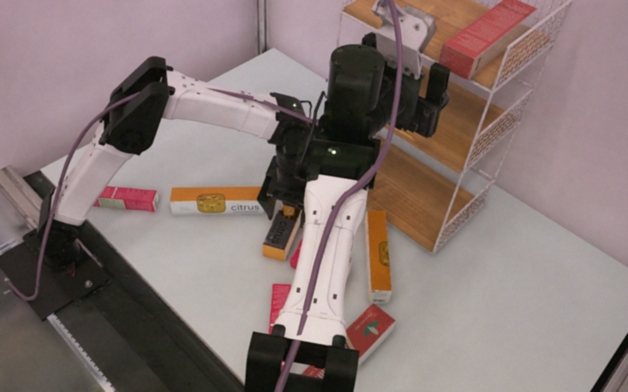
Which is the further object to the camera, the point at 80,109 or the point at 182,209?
the point at 80,109

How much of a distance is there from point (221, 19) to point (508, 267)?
36.56 inches

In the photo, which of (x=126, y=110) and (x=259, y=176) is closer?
(x=126, y=110)

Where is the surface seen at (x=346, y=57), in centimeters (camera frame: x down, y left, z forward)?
(-14.7, -3.5, 59.0)

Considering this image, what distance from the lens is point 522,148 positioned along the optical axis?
115.3cm

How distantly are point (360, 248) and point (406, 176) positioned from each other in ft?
0.731

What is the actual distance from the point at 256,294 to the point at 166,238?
8.91 inches

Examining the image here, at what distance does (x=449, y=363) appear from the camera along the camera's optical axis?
963 millimetres

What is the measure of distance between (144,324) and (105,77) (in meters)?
0.609

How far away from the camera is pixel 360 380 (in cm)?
93.4

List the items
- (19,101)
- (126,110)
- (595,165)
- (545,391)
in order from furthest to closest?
1. (19,101)
2. (595,165)
3. (545,391)
4. (126,110)

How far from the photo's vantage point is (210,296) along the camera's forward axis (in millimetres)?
1028

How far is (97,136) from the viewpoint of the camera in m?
0.858

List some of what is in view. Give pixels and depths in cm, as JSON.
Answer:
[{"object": "pink toothpaste box", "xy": [140, 201], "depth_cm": 113.3}, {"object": "orange toothpaste box", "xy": [373, 237], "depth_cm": 108.2}]

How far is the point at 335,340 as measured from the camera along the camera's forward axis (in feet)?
1.512

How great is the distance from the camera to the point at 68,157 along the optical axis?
2.877 feet

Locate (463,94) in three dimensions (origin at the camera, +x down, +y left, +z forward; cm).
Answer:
(-19.6, -28.8, 106.4)

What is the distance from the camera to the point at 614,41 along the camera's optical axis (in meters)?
0.912
